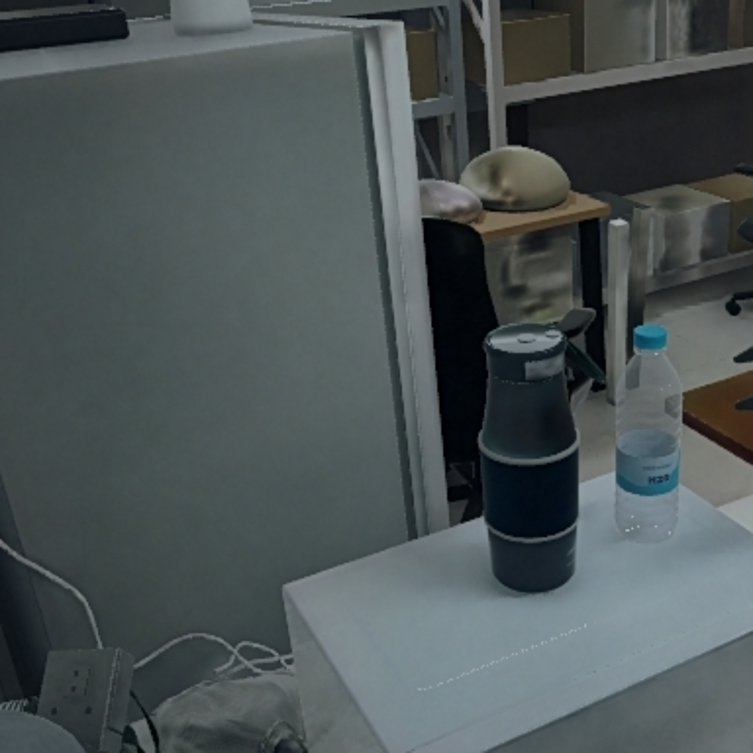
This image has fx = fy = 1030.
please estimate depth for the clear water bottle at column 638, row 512 103.9cm.
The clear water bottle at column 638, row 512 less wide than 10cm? Yes.
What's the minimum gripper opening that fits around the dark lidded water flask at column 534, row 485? 9.0cm.
